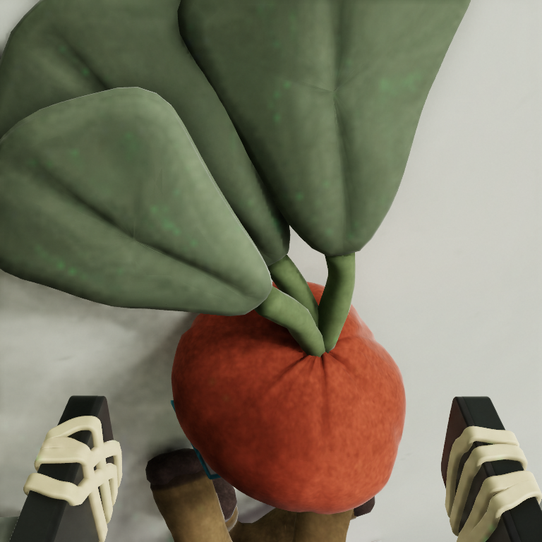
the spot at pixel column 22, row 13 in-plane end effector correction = left by 0.053 m, up by 0.075 m
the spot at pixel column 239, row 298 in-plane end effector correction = left by 0.009 m, up by 0.011 m
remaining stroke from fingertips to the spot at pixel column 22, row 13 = 0.036 m
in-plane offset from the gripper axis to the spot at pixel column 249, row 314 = left by 0.008 m, down by 0.015 m
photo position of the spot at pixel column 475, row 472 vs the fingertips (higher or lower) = lower
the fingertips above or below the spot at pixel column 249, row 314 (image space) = below
